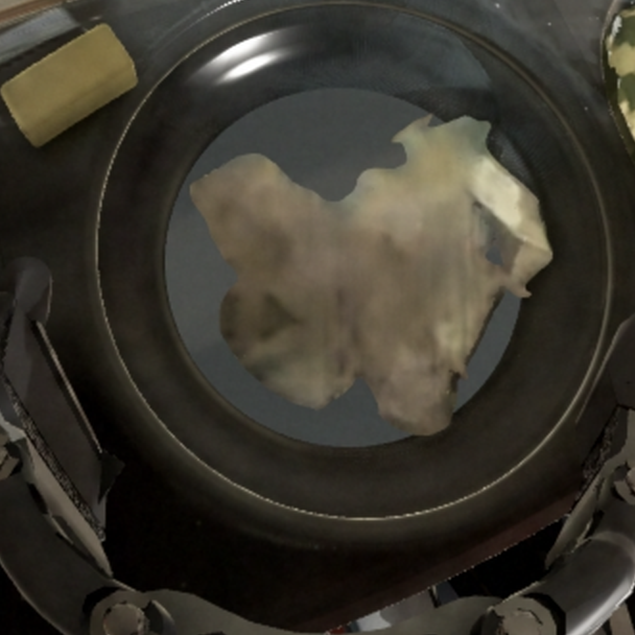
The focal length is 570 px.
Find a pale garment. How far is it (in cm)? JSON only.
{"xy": [421, 281], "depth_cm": 50.4}
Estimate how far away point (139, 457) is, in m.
0.351
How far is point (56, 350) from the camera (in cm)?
35.4
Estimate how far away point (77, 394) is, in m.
0.351
